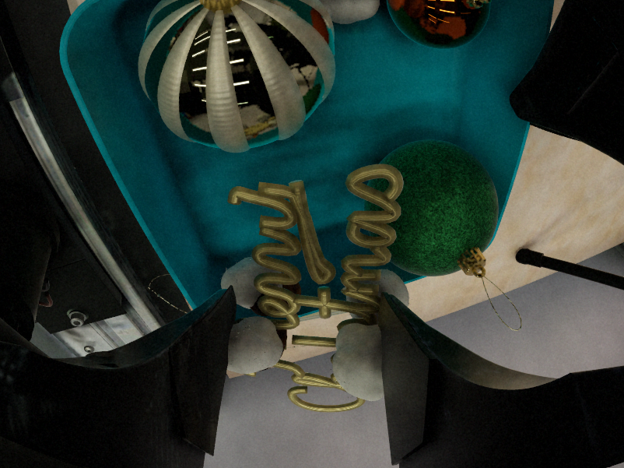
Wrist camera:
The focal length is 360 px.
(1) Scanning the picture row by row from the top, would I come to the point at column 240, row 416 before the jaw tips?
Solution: nope
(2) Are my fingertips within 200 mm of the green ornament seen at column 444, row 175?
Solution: yep
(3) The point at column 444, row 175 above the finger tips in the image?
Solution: yep
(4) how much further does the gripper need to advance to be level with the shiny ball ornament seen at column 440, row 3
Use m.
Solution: 0.065 m
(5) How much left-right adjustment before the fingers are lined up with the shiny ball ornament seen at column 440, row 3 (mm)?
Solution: right by 49 mm
